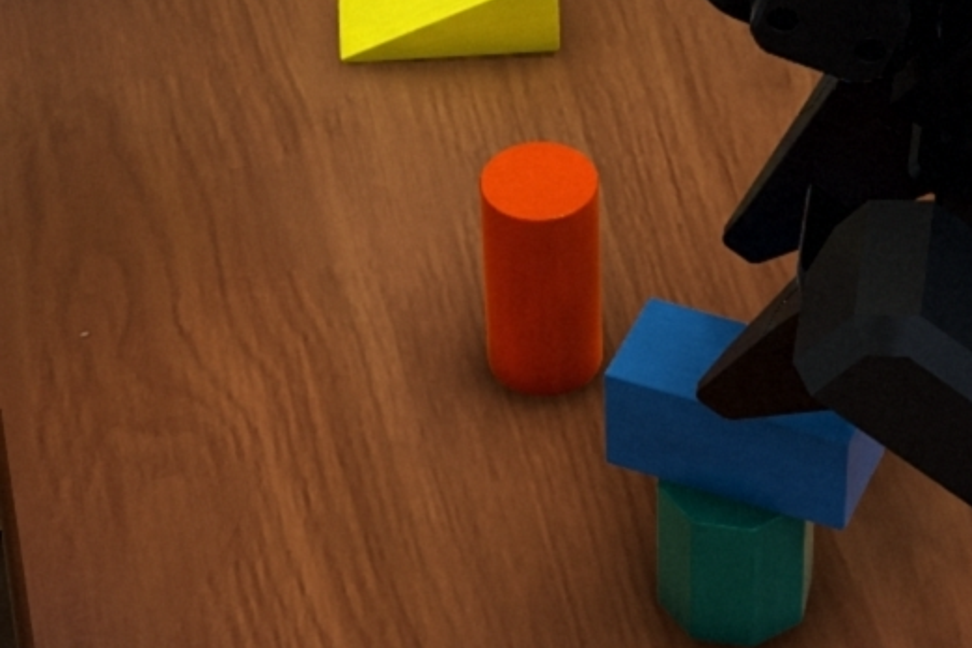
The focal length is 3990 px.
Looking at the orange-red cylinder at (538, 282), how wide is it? Roughly 2.9 cm.
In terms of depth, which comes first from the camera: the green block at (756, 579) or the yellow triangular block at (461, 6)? The green block.
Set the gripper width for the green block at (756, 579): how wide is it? Roughly 3.7 cm.
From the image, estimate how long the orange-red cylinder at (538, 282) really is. Roughly 6.6 cm.
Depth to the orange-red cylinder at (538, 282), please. Roughly 97.4 cm.
